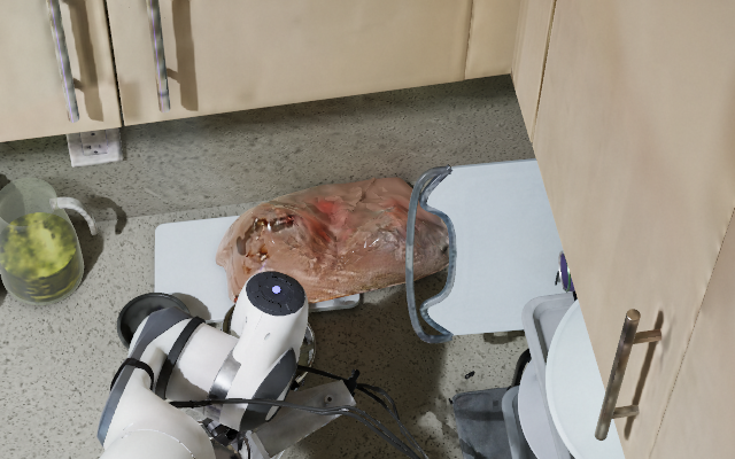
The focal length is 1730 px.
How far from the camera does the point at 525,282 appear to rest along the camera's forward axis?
2175 millimetres

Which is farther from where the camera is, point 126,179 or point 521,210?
point 126,179

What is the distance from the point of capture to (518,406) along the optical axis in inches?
86.32

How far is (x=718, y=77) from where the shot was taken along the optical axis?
121.1 centimetres

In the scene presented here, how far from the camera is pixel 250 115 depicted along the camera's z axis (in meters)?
2.330

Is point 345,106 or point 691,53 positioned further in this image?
point 345,106

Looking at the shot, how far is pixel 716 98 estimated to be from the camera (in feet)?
4.010

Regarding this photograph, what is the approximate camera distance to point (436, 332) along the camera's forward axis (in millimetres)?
2375

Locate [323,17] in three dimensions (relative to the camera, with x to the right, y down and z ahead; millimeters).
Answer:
(-45, -214, 1742)

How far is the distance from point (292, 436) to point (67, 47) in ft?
1.986

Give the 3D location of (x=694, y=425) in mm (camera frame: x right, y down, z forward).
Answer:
(260, 156, 1374)

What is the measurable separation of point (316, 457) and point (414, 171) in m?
0.471

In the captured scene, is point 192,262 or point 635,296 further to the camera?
point 192,262

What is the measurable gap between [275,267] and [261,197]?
0.197 meters

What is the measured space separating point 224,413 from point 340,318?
1.564 feet

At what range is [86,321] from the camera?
2370 millimetres

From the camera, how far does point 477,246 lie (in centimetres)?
214.2
